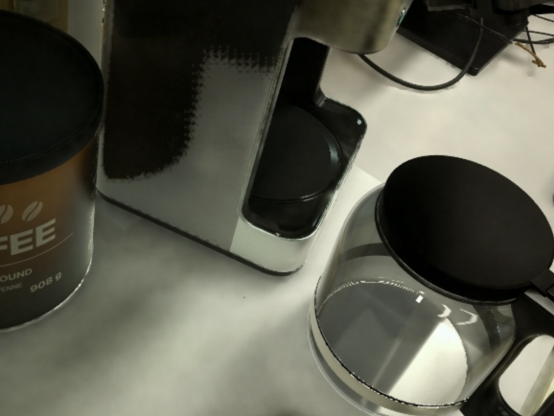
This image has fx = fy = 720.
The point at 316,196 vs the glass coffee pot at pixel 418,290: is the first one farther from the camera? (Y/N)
Y.
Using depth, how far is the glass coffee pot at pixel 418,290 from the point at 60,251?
24.2 cm.
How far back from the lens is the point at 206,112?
51.6 cm.
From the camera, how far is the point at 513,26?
125.9 cm.
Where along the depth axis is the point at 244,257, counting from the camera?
59.9 cm.
